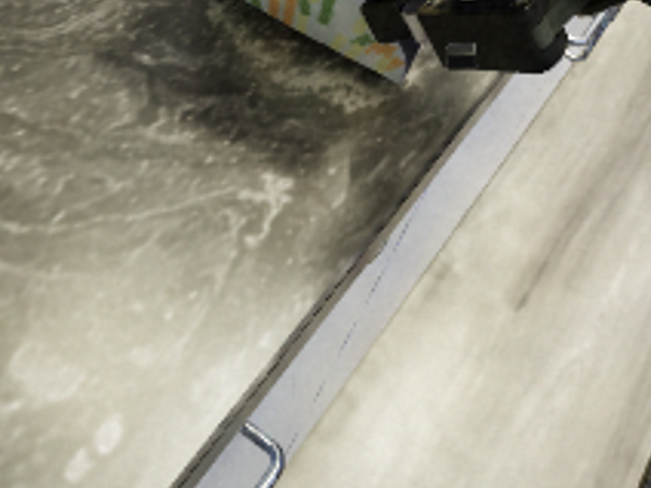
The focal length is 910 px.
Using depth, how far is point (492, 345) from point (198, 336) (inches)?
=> Somewhere around 43.0 inches.
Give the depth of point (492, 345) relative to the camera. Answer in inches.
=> The depth is 54.8 inches.
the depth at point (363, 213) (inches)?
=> Around 15.4 inches.
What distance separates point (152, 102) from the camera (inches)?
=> 15.7 inches or so.
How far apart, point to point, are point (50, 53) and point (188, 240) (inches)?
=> Approximately 4.4 inches.
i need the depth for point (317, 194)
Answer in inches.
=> About 15.4 inches.
